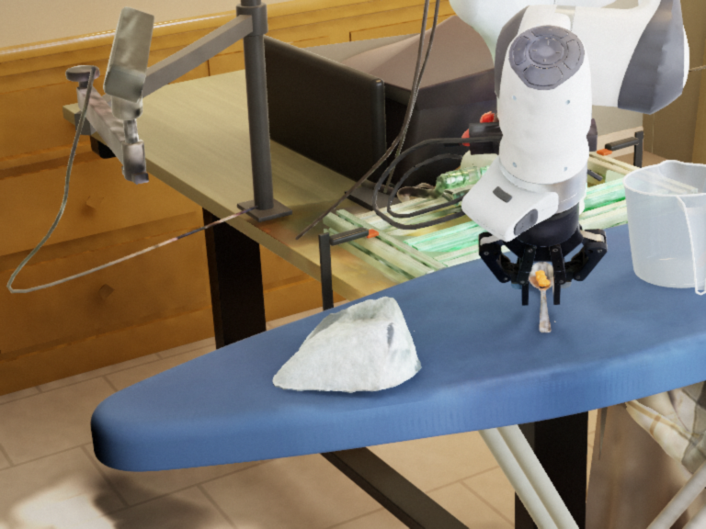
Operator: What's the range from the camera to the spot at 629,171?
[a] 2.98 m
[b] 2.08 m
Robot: b
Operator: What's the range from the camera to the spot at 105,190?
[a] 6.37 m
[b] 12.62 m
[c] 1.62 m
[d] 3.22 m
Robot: d
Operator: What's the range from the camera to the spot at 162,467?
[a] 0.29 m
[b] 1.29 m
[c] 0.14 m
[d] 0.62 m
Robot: b
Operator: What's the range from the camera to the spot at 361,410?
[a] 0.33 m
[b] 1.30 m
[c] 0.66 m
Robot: b
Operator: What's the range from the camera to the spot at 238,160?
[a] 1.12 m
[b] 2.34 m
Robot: b
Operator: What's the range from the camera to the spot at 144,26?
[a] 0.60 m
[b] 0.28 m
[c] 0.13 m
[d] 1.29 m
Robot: d
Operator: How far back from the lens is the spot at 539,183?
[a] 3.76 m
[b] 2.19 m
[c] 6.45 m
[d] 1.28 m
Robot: d
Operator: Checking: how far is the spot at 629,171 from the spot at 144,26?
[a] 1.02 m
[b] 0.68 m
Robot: a
